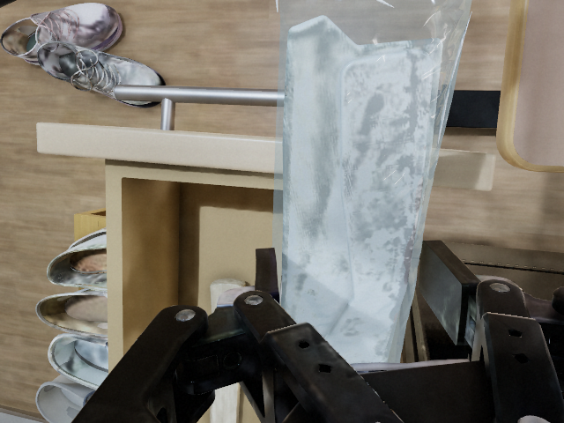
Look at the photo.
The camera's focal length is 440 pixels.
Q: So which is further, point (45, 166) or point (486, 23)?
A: point (45, 166)
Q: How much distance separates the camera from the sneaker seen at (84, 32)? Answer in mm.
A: about 1071 mm
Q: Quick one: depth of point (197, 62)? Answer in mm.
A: about 1081 mm
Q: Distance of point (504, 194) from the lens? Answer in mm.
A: about 960 mm
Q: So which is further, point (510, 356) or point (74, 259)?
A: point (74, 259)
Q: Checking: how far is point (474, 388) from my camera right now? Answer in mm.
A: about 89 mm
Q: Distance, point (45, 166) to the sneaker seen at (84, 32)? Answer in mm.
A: about 395 mm
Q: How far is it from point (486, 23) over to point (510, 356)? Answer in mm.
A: about 1008 mm
